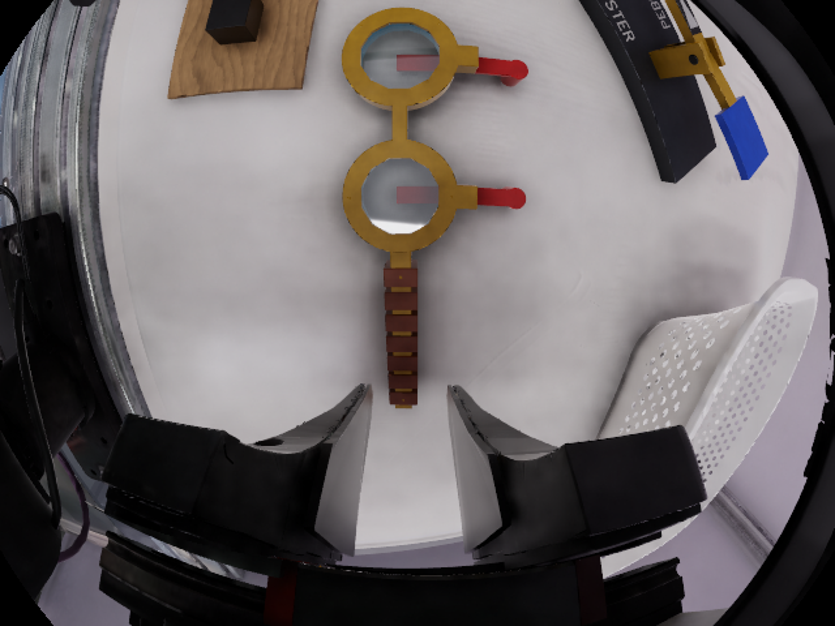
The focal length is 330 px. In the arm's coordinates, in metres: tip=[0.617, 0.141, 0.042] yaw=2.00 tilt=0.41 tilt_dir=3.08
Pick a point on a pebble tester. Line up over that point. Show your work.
Pebble tester: at (667, 65)
Spot straight below the gripper: (405, 355)
Gap right in the image: about 0.151 m
Gap up in the image: about 0.169 m
Image right, in the arm's axes = (cos(yaw), sin(yaw)) = (cos(2.00), sin(2.00)) = (-0.416, 0.909)
Image up, in the arm's axes = (-sin(yaw), cos(yaw)) = (-0.909, -0.416)
Move = gap right * image right + gap up * image up = 0.151 * (-0.416, 0.909) + 0.169 * (-0.909, -0.416) = (-0.216, 0.067) m
Target = tip + move = (0.617, 0.141) + (-0.216, 0.067) = (0.401, 0.208) m
Length of the move = sqrt((-0.216)^2 + 0.067^2) = 0.226 m
Lined up already (within 0.02 m)? 0.226 >= 0.02, so no
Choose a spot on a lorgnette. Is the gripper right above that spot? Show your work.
Lorgnette: at (395, 287)
Spot straight below the gripper: (405, 355)
Gap right in the image: about -0.004 m
Gap up in the image: about 0.035 m
Image right, in the arm's axes = (cos(yaw), sin(yaw)) = (cos(2.00), sin(2.00)) = (-0.416, 0.909)
Image up, in the arm's axes = (-sin(yaw), cos(yaw)) = (-0.909, -0.416)
Move = gap right * image right + gap up * image up = -0.004 * (-0.416, 0.909) + 0.035 * (-0.909, -0.416) = (-0.030, -0.018) m
Target = tip + move = (0.617, 0.141) + (-0.030, -0.018) = (0.587, 0.123) m
Length of the move = sqrt((-0.030)^2 + (-0.018)^2) = 0.035 m
Lined up (within 0.02 m)? 0.035 >= 0.02, so no
